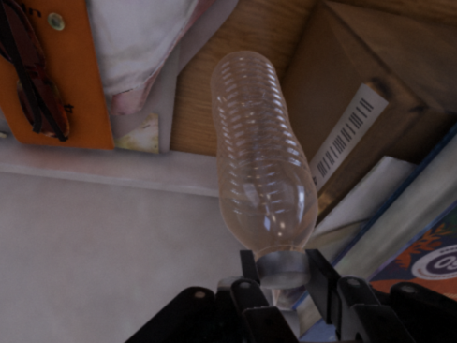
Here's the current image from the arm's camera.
- How much should the end effector move right or left, up or down, and forward or back to get to the glasses at pixel 1,30? Reply in plain English.
- 7.5 inches to the left, 5.7 inches up and 2.9 inches forward in the hand's frame.
